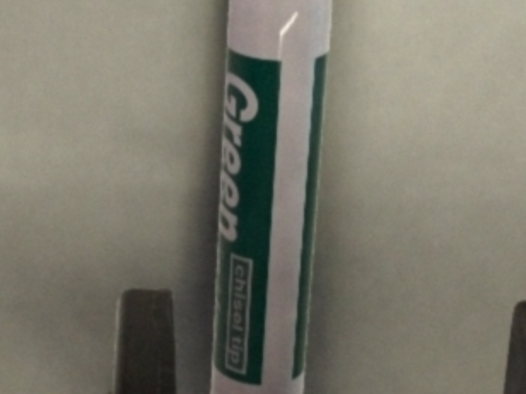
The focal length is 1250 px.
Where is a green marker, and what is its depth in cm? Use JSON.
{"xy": [280, 234], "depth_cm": 22.4}
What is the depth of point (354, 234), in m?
0.24
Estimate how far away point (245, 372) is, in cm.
23.4
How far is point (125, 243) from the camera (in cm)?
24.4
